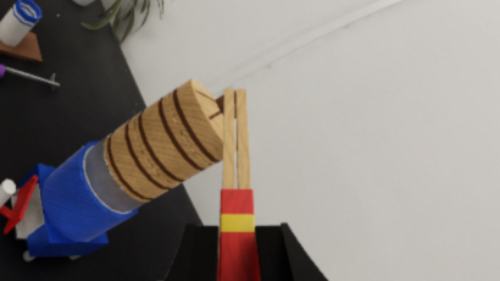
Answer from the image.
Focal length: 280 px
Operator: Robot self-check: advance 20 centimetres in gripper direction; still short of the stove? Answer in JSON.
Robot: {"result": false}
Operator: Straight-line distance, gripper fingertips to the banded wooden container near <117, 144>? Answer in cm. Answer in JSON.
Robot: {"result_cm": 14.8}
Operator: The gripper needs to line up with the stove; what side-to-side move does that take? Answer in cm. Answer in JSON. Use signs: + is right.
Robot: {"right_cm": -15.9}
